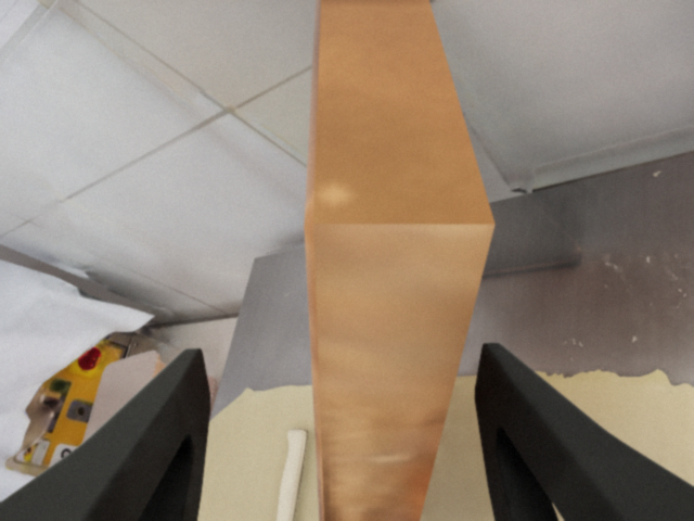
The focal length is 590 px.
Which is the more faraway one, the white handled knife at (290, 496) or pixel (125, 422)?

The white handled knife at (290, 496).

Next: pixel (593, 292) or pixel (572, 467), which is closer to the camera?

Pixel (572, 467).

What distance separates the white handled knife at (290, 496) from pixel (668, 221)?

367 millimeters.

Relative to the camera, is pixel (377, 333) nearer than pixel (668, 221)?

Yes.

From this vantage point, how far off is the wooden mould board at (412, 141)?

72 millimeters.

